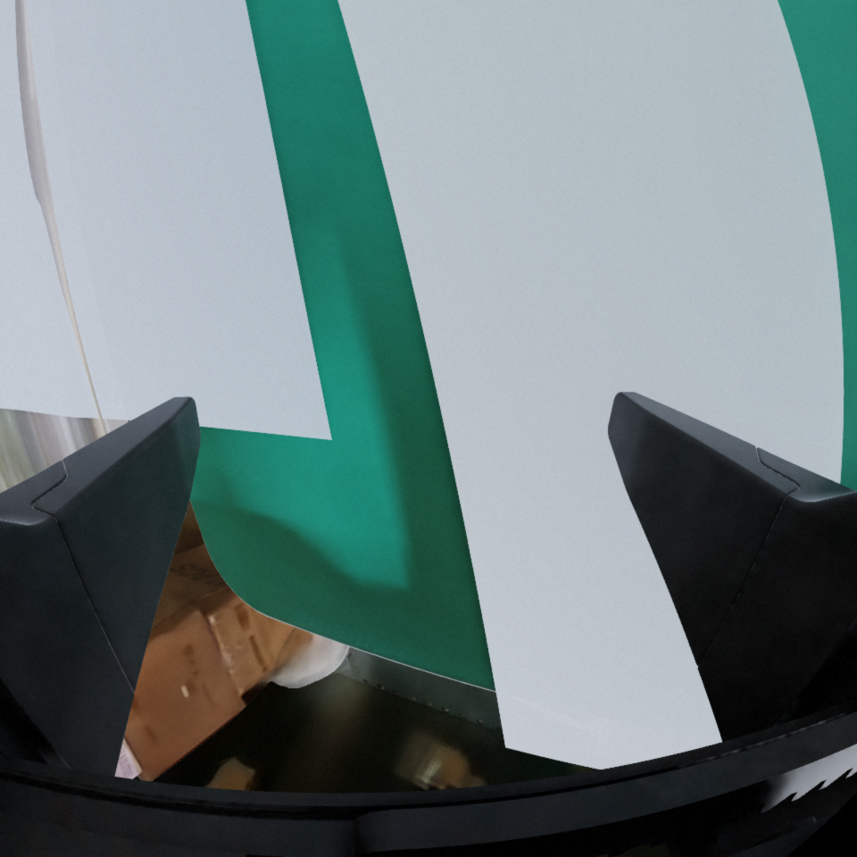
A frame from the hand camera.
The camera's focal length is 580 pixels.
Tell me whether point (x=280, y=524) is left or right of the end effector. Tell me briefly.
That's left.

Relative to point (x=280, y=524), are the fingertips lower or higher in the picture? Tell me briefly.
The fingertips are higher in the picture.

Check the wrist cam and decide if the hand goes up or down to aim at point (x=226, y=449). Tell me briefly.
Camera frame says down.

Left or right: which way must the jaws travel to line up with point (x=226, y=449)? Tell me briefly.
Left, that's it.

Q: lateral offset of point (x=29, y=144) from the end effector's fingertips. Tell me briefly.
That's 175mm left.

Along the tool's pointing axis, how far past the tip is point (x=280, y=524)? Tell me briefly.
I'd say 63mm.

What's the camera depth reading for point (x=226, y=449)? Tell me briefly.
213mm from the camera.

